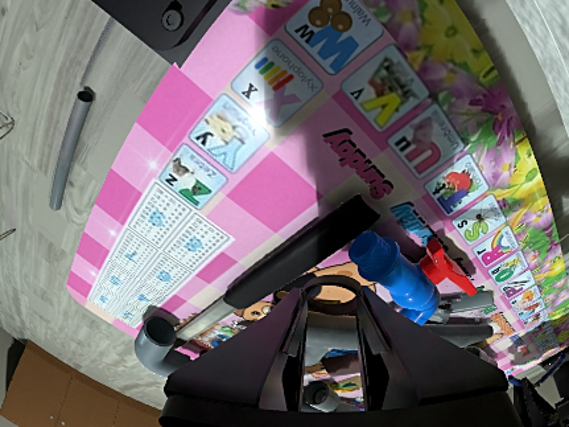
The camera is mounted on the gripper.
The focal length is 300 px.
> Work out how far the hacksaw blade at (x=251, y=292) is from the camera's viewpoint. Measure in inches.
7.7
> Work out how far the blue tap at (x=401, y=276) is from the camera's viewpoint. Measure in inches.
6.1
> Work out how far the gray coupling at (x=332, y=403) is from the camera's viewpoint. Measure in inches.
12.2
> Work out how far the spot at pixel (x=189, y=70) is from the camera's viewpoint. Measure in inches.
4.6
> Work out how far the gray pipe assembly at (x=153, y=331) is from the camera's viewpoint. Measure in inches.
10.3
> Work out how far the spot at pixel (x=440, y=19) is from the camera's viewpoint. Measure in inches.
3.6
